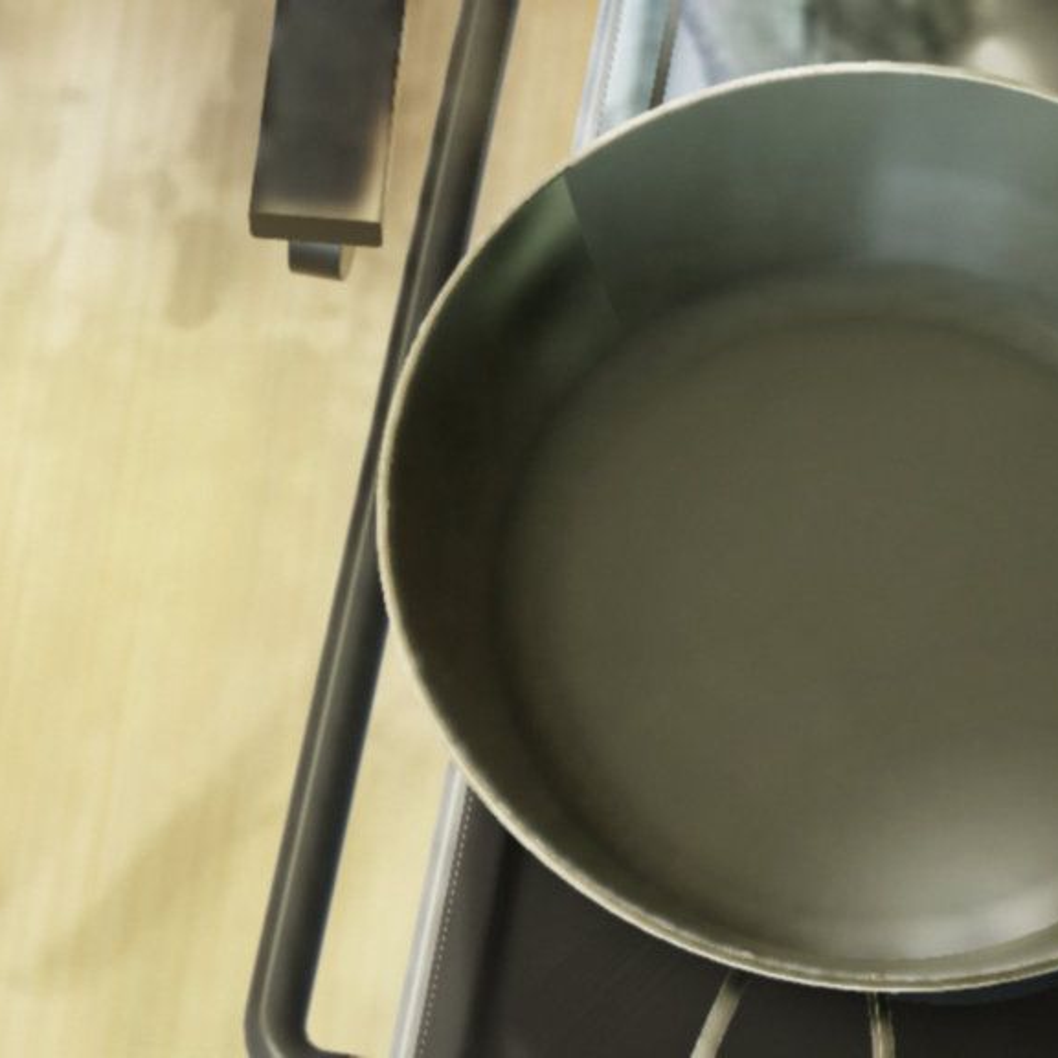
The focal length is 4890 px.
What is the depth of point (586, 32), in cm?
280.0
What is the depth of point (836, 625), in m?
1.641
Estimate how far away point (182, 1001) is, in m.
2.560
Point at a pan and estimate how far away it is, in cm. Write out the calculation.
Position in the image: (708, 502)
Edge pixels: (817, 66), (817, 986)
Apparent size = 986 - 66 = 920 px
Real size ≈ 31.0 cm
Depth = focal length · real size / apparent size = 4890 · 31.0 / 920 = 164.8 cm
